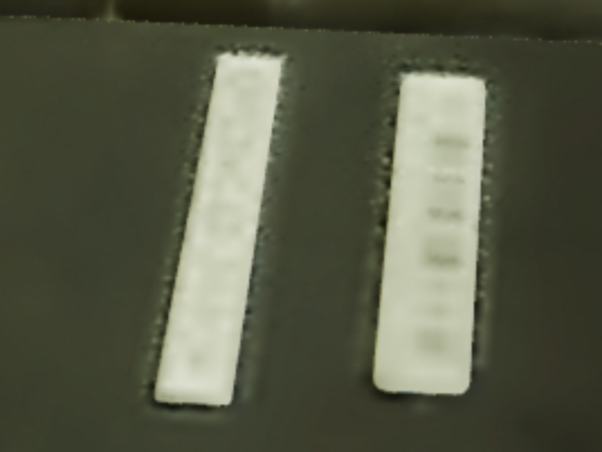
A string stretched from pixel column 347, row 1 to pixel column 578, row 82 would measure 3 cm.
From the viewpoint of this photo, pixel column 254, row 232 is 13 cm away.
Looking through the camera, pixel column 520, row 172 is about 14 cm away.
The camera sees pixel column 353, row 302 at a depth of 13 cm.
